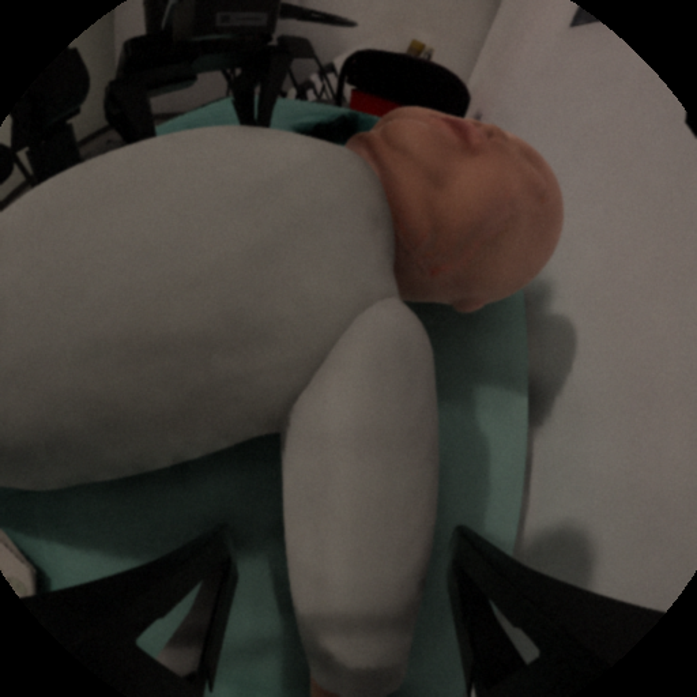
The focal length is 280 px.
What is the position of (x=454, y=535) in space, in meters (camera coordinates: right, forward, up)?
(0.036, 0.078, -0.064)

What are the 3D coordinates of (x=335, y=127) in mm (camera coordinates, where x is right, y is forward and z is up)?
(-23, 405, 399)

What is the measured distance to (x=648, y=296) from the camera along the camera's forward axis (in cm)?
11.7

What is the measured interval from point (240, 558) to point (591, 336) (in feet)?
0.904

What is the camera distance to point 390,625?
0.052 m

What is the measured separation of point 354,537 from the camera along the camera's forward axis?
57mm

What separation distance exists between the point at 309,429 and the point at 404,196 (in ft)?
0.264

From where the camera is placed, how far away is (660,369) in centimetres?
9.8

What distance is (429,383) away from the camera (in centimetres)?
7.3

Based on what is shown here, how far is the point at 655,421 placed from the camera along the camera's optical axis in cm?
9.3

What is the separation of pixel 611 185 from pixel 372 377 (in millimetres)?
309

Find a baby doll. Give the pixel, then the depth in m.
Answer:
[135, 328], 0.047 m

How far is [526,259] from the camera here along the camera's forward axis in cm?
10.7

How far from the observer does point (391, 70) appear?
1.932 feet

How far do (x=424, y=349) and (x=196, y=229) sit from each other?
0.063m

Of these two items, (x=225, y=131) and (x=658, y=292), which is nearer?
(x=225, y=131)

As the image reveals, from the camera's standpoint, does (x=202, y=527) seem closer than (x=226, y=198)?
No

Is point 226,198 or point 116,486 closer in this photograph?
point 226,198
